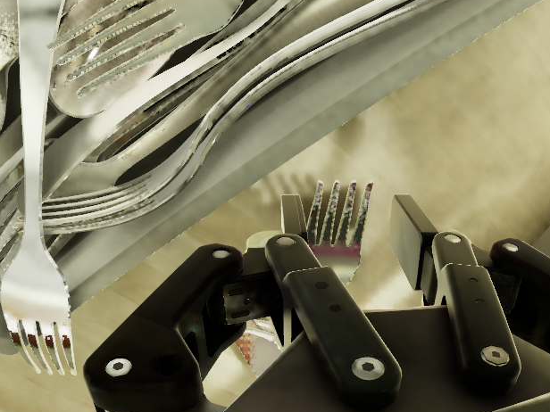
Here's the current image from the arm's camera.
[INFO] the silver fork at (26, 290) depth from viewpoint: 137mm
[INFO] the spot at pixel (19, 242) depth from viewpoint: 161mm
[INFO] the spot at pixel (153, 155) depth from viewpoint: 172mm
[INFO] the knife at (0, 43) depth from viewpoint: 117mm
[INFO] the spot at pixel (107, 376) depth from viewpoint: 76mm
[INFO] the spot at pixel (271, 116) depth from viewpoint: 149mm
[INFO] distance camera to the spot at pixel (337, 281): 99mm
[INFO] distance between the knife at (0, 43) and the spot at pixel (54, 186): 52mm
